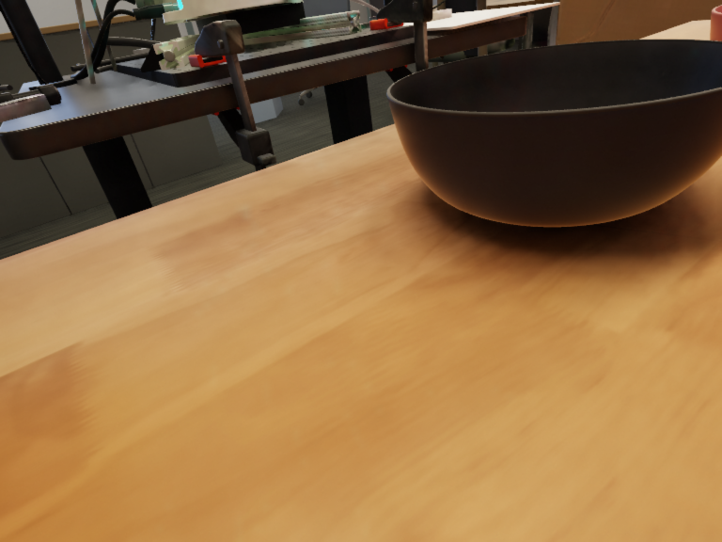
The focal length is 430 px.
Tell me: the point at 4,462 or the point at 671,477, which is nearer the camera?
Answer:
The point at 671,477.
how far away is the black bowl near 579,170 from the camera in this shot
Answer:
0.163 m.
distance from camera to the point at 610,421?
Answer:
0.120 m.
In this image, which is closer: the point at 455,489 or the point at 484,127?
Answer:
The point at 455,489.
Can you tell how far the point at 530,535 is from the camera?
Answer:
0.098 m.
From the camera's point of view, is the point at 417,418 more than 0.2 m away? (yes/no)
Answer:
No.
